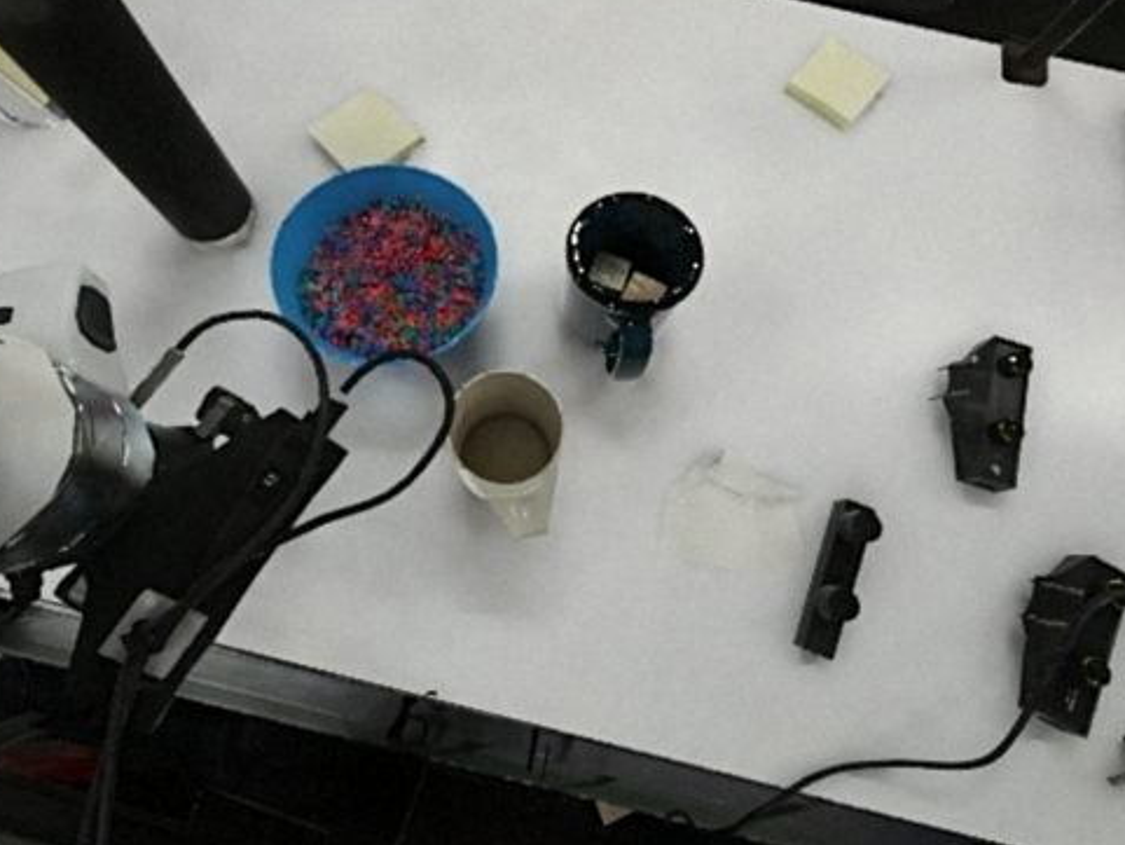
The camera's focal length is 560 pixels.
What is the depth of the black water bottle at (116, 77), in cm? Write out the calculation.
True size ≈ 7.1 cm
Edges: (71, 121), (151, 44)
Size in pixels = √((151 − 71)² + (121 − 44)²) = 111 px
Distance from the camera = focal length × true size / size in pixels = 560 × 7.1 / 111 = 35.8 cm
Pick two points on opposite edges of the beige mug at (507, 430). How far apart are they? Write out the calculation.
True size ≈ 9.3 cm
Edges: (493, 507), (519, 369)
Size in pixels = √((519 − 493)² + (507 − 369)²) = 140 px
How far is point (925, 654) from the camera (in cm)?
43.9
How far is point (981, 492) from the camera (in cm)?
47.5
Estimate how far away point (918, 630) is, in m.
0.443
